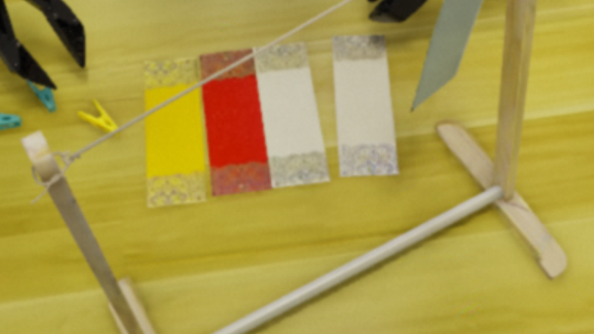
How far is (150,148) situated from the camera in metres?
0.939

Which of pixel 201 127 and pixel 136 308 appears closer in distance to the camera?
pixel 136 308

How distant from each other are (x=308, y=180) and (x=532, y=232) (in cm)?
25.9

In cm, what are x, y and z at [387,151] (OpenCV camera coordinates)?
(10.8, -1.8, 93.1)

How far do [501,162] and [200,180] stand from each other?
1.129 ft

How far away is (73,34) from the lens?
93.5 cm

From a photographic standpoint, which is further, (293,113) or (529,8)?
(293,113)

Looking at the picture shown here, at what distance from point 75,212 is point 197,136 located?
49.9cm

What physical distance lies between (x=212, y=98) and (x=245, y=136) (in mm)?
71

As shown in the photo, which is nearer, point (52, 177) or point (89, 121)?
point (52, 177)

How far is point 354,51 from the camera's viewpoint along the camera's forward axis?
100.4 cm

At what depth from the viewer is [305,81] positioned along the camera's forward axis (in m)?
0.982

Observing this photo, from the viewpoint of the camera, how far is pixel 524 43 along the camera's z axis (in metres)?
0.696

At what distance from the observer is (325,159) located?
0.927 meters

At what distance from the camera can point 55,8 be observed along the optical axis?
912 millimetres

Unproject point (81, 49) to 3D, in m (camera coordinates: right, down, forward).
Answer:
(-0.261, -0.142, 0.942)

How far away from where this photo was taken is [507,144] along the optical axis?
0.813 meters
